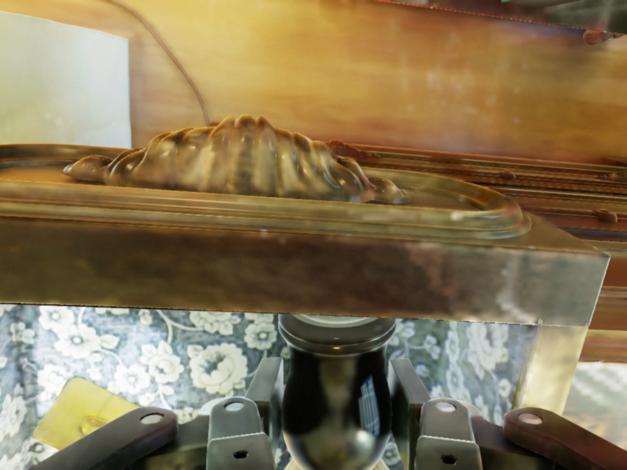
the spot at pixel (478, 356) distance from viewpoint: 14.4 cm.
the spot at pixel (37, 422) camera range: 17.2 cm.
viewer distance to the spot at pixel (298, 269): 10.4 cm.
